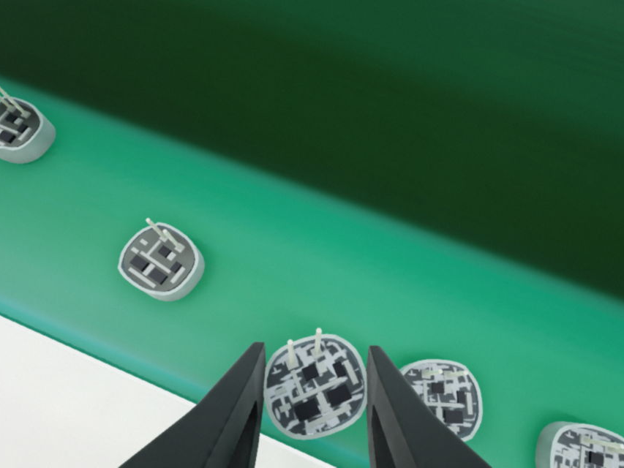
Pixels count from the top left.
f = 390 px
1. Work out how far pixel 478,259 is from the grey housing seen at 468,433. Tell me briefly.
roughly 6.6 cm
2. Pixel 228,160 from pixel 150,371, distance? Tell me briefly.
It's about 9.2 cm.
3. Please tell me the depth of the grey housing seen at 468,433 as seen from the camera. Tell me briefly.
Close to 12.4 cm.
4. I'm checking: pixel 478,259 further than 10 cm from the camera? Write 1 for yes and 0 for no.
1
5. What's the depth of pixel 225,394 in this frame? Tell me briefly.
Somewhere near 7.7 cm.
